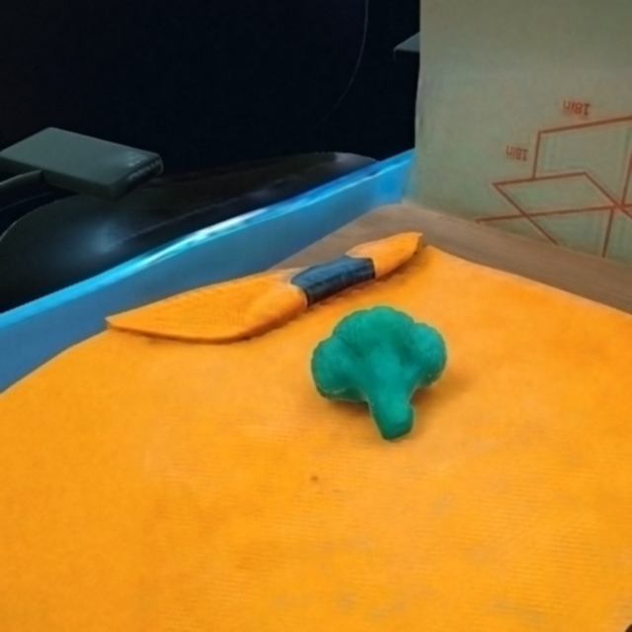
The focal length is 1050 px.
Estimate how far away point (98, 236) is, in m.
1.172
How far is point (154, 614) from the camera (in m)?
0.344
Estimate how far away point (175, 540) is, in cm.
37.3
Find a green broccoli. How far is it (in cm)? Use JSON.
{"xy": [390, 343], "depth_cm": 41.0}
